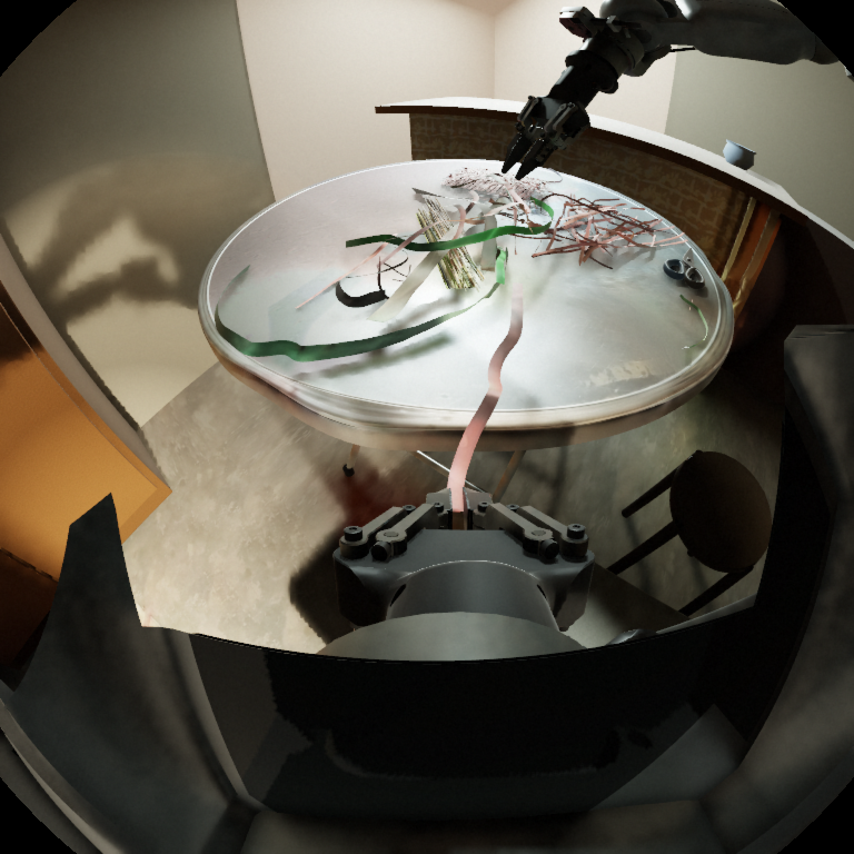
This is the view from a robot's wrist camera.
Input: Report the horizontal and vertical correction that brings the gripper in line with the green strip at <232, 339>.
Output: Left: 10.6 inches, up: 4.9 inches.
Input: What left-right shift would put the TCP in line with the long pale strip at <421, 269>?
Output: Left: 1.4 inches.
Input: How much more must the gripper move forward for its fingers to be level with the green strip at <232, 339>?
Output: Approximately 7.5 inches.
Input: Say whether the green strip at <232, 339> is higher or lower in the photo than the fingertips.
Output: Higher.
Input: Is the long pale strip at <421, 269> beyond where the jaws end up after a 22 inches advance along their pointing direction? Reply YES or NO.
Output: NO.
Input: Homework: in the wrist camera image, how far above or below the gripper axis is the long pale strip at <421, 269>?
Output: Up: 8.4 inches.
